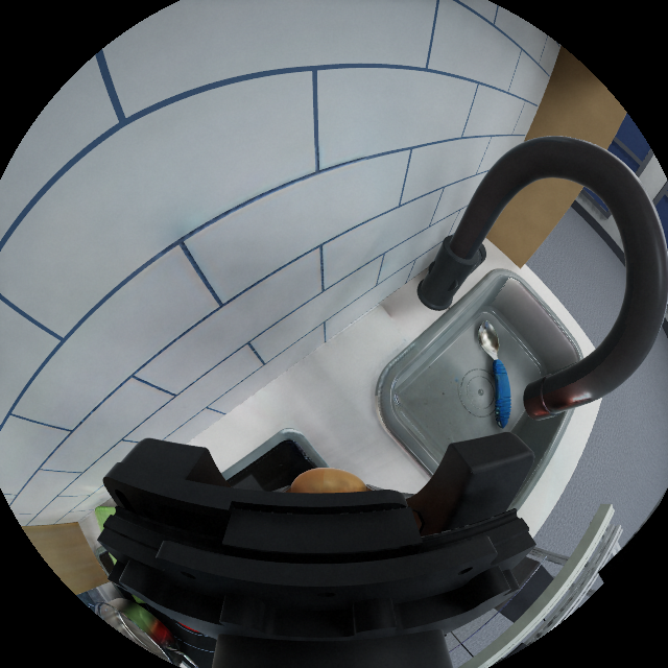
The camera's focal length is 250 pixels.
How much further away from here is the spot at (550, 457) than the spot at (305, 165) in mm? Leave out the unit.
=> 88
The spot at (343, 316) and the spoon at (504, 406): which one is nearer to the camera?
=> spot at (343, 316)
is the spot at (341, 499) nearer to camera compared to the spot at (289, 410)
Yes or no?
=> yes
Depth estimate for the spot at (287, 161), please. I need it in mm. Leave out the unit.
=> 63
